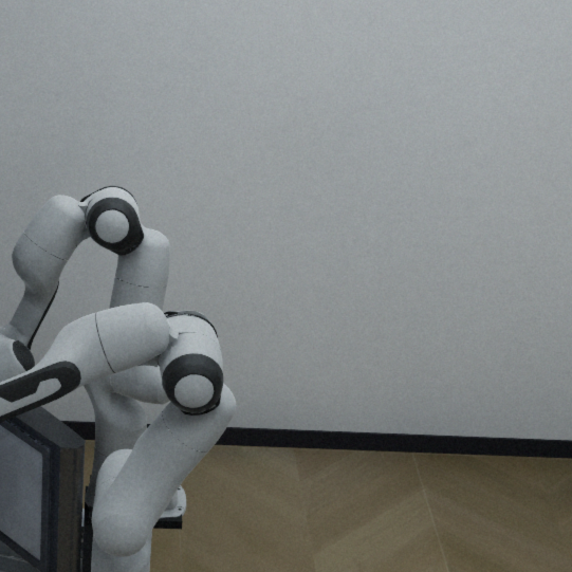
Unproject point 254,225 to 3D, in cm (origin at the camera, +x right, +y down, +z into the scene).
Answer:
(-10.0, -18.8, 492.5)

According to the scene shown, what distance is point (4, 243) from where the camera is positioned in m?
4.87

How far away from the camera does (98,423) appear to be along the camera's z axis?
3330mm

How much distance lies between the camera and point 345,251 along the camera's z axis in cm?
499.4

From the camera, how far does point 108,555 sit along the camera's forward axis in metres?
2.88

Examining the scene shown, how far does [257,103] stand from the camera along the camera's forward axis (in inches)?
186.86

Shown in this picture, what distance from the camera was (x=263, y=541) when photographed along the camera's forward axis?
4792 millimetres

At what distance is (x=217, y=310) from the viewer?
504.5 cm

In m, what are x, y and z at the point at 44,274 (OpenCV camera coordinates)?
(-0.493, -0.024, 3.198)

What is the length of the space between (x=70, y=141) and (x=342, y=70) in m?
0.84

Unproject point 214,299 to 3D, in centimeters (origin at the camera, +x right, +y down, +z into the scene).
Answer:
(-23.0, 4.4, 502.7)

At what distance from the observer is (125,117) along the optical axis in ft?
15.50

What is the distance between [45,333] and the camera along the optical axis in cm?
502.4
